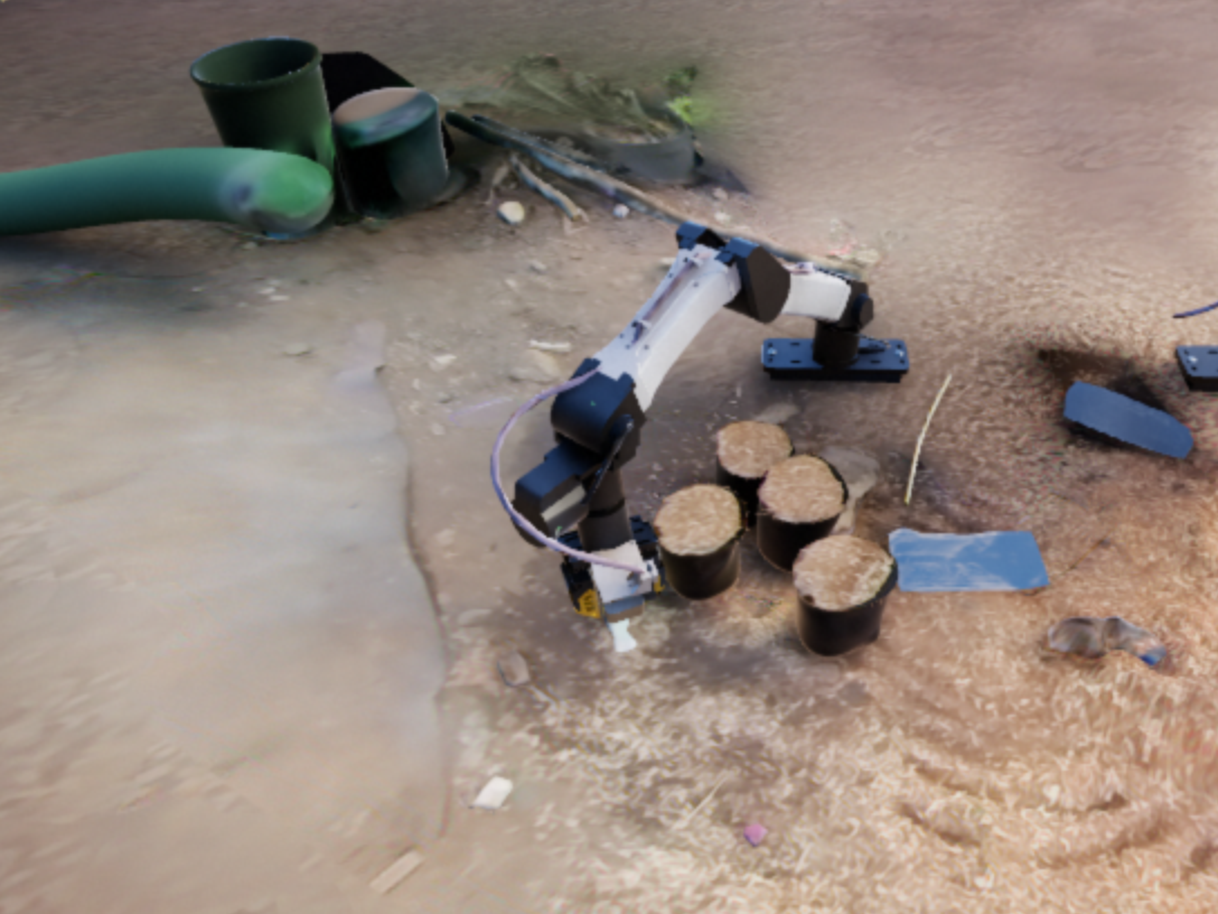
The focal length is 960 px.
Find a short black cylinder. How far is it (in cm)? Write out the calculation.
Location: (854, 579)
Endpoints: (845, 535), (845, 653)
Size in the image = 653 - 535 = 118 px
Physical size ≈ 12.5 cm
Distance from the camera = focal length × physical size / size in the image = 960 × 12.5 / 118 = 101.7 cm
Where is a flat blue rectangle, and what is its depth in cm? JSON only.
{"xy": [930, 574], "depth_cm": 109.7}
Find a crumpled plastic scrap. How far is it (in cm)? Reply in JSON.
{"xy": [1087, 637], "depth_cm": 98.1}
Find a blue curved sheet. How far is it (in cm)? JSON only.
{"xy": [1169, 431], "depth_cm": 122.8}
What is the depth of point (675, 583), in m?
1.089
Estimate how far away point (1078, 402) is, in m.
1.274
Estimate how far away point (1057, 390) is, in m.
1.310
